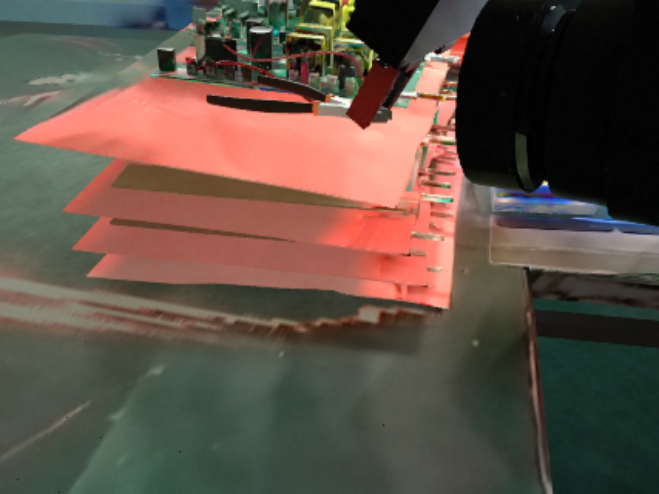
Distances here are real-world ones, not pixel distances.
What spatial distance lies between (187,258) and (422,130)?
230mm

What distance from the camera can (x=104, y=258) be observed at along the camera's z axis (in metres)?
0.65

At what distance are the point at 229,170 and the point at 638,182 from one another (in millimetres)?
393

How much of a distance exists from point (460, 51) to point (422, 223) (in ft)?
1.82

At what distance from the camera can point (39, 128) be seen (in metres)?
0.59

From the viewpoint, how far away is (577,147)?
0.19 metres

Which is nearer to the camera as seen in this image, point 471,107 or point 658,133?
point 658,133

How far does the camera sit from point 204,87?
26.70 inches

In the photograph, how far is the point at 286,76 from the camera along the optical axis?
697 millimetres

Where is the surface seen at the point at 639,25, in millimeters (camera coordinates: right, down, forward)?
(79, -57, 177)

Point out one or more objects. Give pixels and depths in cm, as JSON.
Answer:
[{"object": "salmon-pink sheet", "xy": [385, 230], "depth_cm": 55.7}]

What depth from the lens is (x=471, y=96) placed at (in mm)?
203

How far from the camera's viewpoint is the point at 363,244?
0.55 metres

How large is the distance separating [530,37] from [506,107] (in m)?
0.02

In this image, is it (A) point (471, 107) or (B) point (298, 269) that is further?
(B) point (298, 269)

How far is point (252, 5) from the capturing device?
0.81m

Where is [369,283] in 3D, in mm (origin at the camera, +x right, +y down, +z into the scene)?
(35, 32, 604)

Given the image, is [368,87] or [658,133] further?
[368,87]
